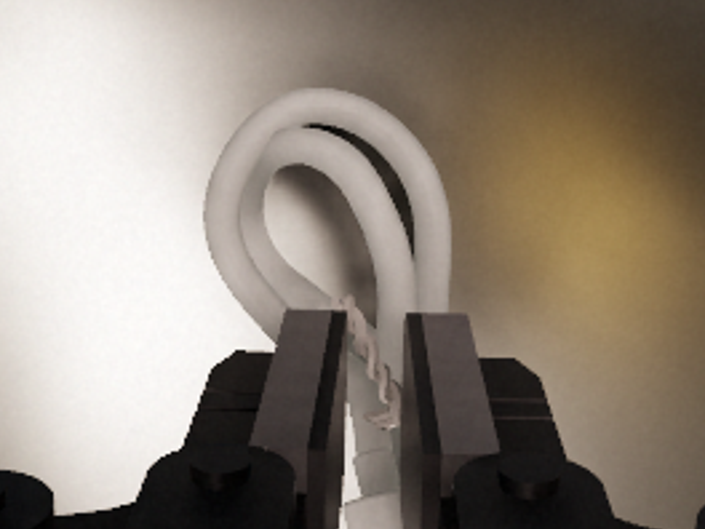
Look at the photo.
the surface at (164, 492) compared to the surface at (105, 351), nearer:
the surface at (164, 492)
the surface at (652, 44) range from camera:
0.168 m
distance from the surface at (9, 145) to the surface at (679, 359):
0.087 m
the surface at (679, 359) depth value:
0.180 m
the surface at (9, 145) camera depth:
0.174 m
